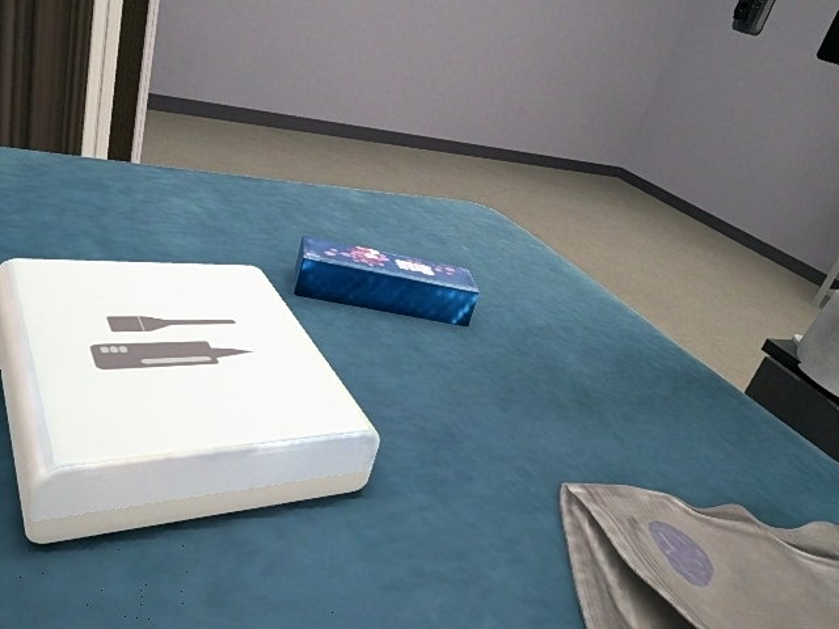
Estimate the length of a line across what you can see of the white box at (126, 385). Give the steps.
True size ≈ 17.1 cm
Opposite edges: (5, 404), (323, 356)
Size in pixels = √((323 - 5)² + (404 - 356)²) = 322 px
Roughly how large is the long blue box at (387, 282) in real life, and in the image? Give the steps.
True size ≈ 16.3 cm
Opposite edges: (296, 264), (477, 300)
Size in pixels = √((477 - 296)² + (300 - 264)²) = 185 px
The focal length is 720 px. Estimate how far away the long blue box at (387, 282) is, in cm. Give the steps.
Distance = focal length · true size / size in pixels = 720 · 16.3 / 185 = 63.4 cm
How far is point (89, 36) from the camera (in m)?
1.222
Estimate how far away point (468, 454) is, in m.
0.486
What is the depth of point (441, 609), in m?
0.361
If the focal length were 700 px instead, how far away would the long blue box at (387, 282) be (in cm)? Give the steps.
Distance = focal length · true size / size in pixels = 700 · 16.3 / 185 = 61.7 cm
